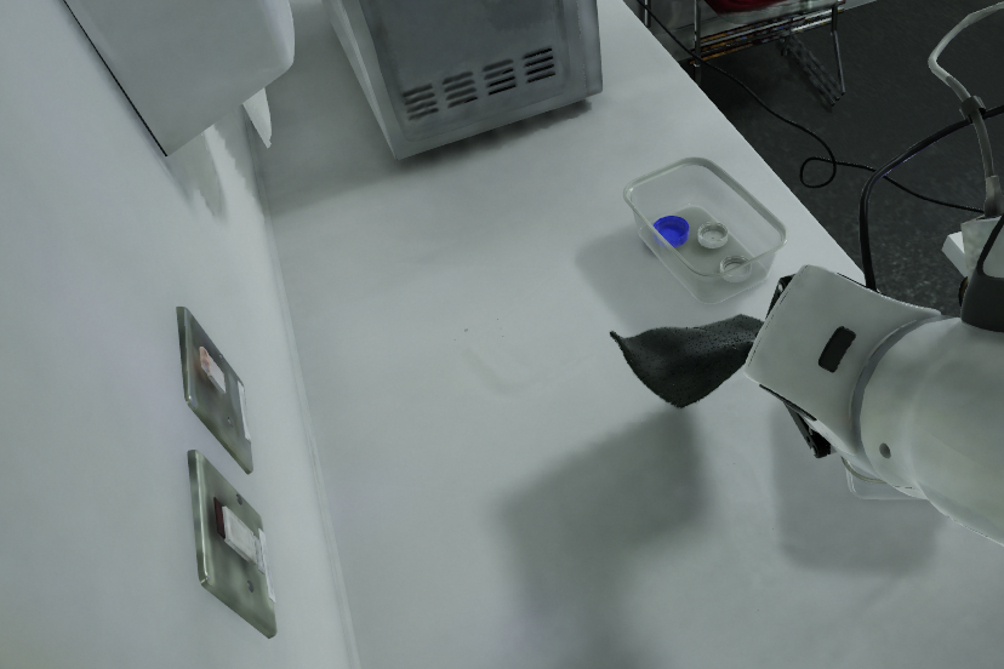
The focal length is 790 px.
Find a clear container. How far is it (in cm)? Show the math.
Pixel: (748, 229)
Endpoints: (664, 264), (741, 186)
Size in pixels = √((741 − 664)² + (264 − 186)²) = 110 px
True size ≈ 11.4 cm
Distance = focal length × true size / size in pixels = 790 × 11.4 / 110 = 81.9 cm
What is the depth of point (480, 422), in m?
0.742
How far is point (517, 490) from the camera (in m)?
0.694
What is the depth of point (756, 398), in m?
0.726
